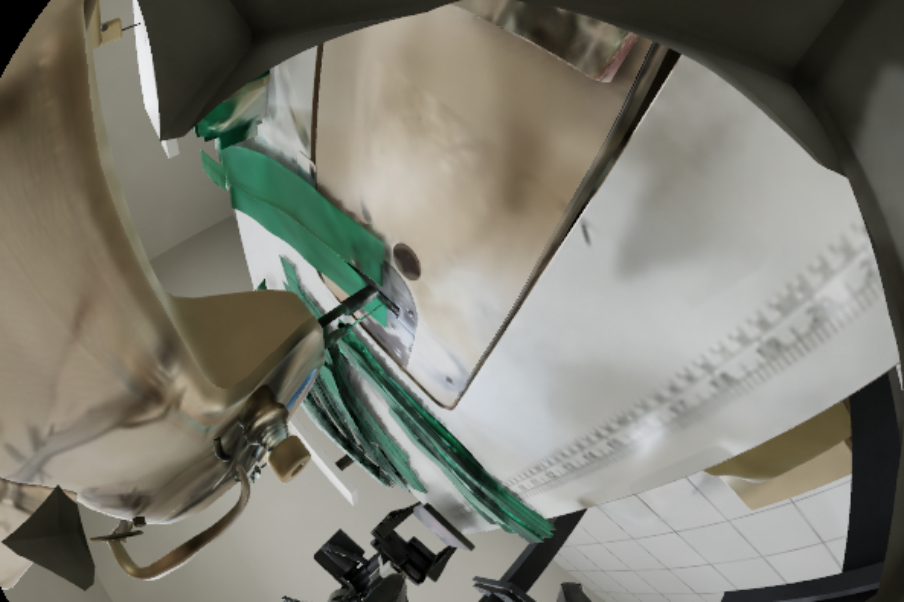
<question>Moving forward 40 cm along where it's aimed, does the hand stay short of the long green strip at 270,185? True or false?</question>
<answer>false</answer>
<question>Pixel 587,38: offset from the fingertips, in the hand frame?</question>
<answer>right by 2.9 cm, up by 14.9 cm, forward by 3.3 cm</answer>
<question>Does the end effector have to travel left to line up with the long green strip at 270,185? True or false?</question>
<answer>true</answer>
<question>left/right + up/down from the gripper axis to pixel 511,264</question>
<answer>right by 1.0 cm, up by 7.9 cm</answer>
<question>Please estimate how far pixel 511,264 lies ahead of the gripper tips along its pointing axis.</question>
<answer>10.6 cm</answer>
